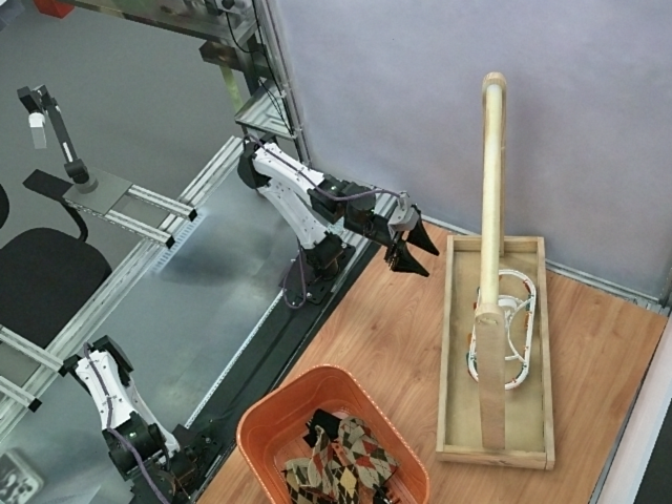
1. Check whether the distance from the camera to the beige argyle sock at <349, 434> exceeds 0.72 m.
yes
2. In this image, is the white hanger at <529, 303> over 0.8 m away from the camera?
yes
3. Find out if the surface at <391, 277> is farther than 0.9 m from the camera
yes
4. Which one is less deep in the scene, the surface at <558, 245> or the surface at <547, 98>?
the surface at <547, 98>
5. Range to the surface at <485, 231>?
approximately 1.13 m
